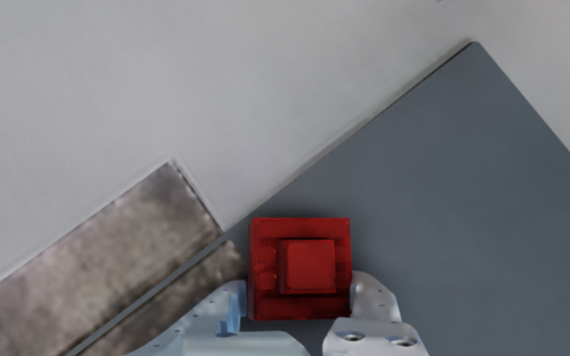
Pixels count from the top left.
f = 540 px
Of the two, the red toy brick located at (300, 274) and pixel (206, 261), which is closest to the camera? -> The red toy brick located at (300, 274).
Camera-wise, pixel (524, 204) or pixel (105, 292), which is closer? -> Pixel (105, 292).
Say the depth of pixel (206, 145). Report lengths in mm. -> Roughly 199 millimeters.
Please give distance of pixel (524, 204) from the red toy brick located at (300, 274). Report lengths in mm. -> Roughly 107 millimeters.
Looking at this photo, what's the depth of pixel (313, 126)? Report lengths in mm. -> Roughly 209 millimeters.
